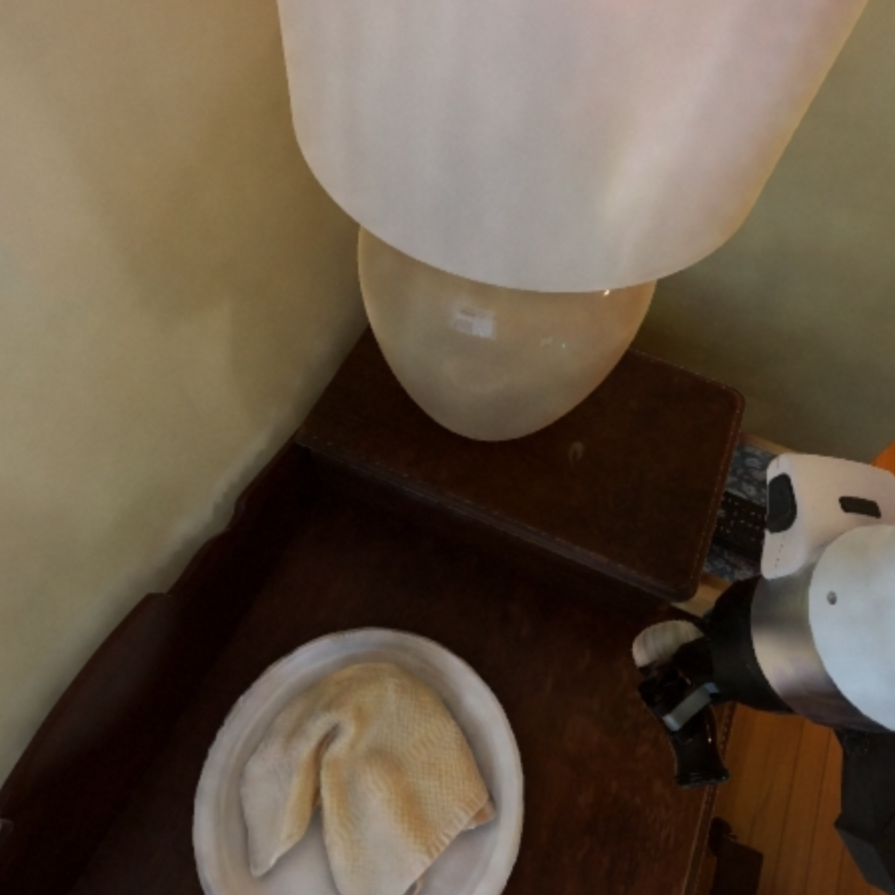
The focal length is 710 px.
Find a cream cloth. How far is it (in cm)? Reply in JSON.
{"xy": [401, 809], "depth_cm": 54.7}
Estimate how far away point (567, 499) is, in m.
0.634
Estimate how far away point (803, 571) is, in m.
0.319
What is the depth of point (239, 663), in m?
0.655
